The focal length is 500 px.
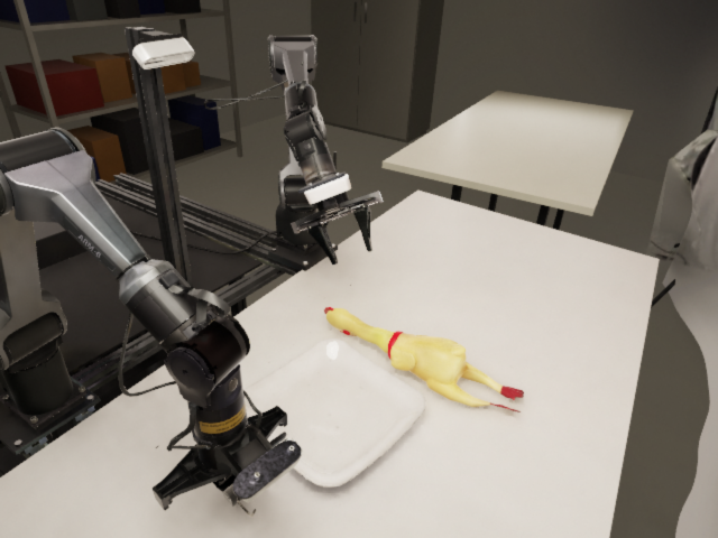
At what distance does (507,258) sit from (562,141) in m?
1.061

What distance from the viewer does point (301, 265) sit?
3.631 feet

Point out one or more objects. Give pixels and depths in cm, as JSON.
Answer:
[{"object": "yellow rubber chicken", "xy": [438, 354], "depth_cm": 78.4}]

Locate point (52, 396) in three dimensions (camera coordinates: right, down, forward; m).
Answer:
(-0.429, 0.178, 0.693)

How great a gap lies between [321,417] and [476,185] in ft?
3.545

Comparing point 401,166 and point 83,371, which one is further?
point 401,166

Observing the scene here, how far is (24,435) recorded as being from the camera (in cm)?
69.2

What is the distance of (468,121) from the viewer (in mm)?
2207

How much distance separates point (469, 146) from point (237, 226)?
1.026 m

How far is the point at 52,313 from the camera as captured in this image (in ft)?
2.202

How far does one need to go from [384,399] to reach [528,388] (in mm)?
248

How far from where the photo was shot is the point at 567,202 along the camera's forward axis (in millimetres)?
1493

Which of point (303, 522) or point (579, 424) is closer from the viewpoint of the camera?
point (303, 522)

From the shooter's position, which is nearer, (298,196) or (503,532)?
(503,532)

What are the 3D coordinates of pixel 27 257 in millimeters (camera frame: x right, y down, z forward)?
(-388, -14, 580)

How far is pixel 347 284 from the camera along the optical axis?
3.511ft

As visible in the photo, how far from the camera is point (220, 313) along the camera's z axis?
0.451 m

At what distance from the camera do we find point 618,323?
990mm
